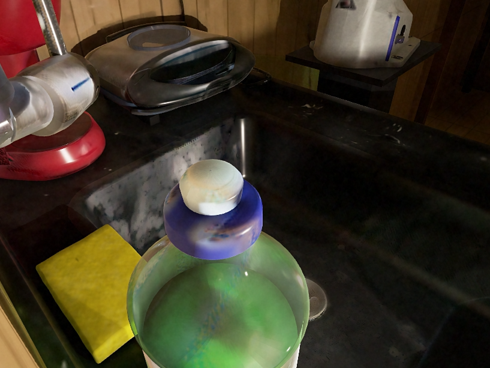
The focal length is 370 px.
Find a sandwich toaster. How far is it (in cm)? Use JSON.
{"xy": [125, 79], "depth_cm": 51.6}
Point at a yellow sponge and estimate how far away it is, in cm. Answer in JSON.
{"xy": [84, 299], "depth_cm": 30.1}
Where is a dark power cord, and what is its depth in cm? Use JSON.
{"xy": [182, 6], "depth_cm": 75.6}
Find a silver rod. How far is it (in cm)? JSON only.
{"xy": [51, 37], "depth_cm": 16.4}
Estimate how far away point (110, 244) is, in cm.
34.8
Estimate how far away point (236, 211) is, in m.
0.097
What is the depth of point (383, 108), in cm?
78.0
